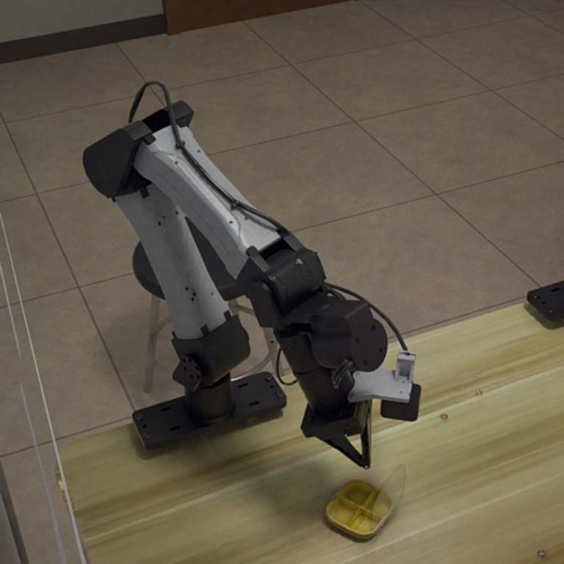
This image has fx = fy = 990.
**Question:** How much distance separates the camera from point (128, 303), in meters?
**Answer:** Roughly 2.82m

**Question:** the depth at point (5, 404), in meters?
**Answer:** Roughly 2.49m

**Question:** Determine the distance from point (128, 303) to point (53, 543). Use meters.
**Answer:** Roughly 0.86m

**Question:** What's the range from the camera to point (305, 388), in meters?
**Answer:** Roughly 1.10m

